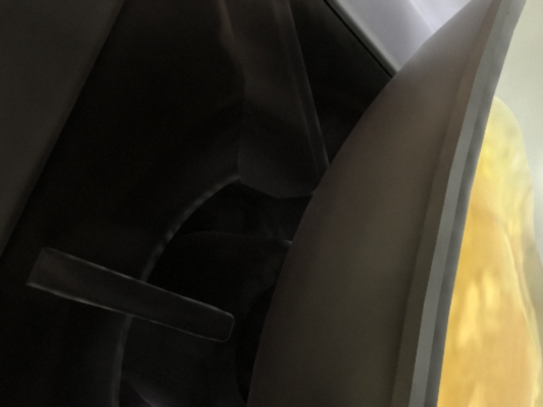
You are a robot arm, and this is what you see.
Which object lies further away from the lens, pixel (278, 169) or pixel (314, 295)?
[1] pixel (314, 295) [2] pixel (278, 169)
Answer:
[2]
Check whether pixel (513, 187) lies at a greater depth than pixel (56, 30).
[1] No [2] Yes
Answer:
[2]
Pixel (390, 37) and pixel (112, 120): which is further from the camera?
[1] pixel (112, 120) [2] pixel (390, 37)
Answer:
[2]
